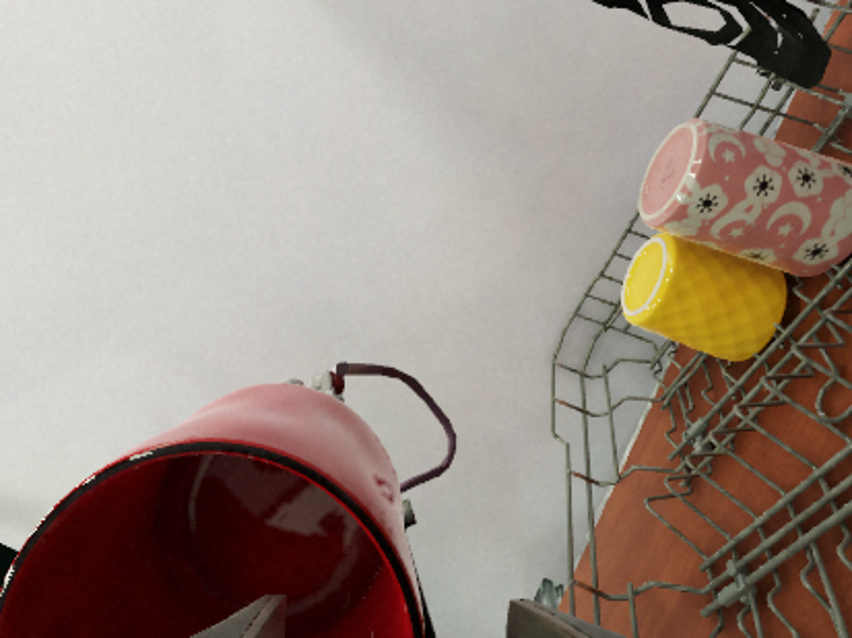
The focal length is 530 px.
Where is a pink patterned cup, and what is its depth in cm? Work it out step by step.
Pixel: (727, 178)
Opposite edges: (739, 258), (776, 140)
Size in pixels = √((776 − 739)² + (258 − 140)²) = 124 px
Physical size ≈ 8.5 cm
Depth = focal length × physical size ÷ size in pixels = 530 × 8.5 ÷ 124 = 36.3 cm
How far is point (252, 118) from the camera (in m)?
0.66
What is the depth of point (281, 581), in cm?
18.4
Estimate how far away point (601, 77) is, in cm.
58.9
